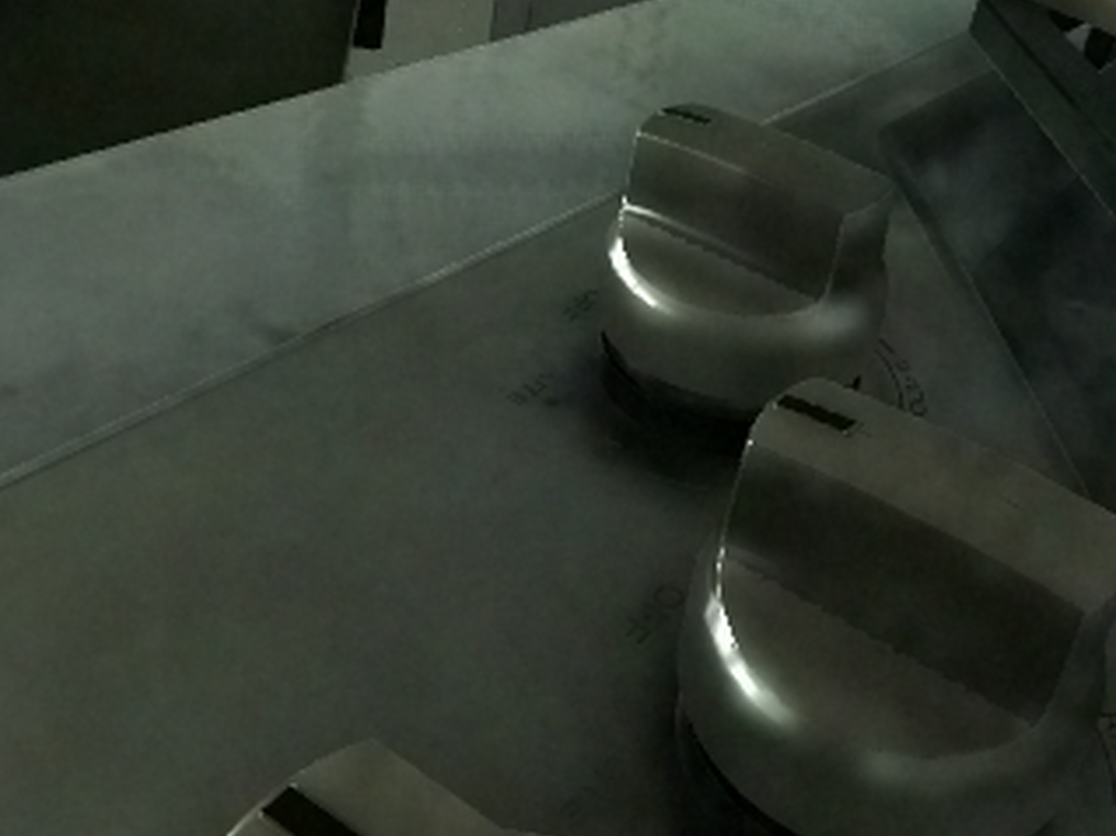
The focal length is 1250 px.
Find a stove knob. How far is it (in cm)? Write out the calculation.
Location: (1016, 575)
Opposite edges: (696, 558), (1098, 727)
Size in the image = sqrt((1098 - 696)**2 + (727 - 558)**2) = 436 px
Real size ~ 4.1 cm
Distance = focal length * real size / size in the image = 1250 * 4.1 / 436 = 11.8 cm
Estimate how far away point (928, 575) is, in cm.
11.4
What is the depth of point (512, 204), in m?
0.243
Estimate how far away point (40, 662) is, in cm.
12.8
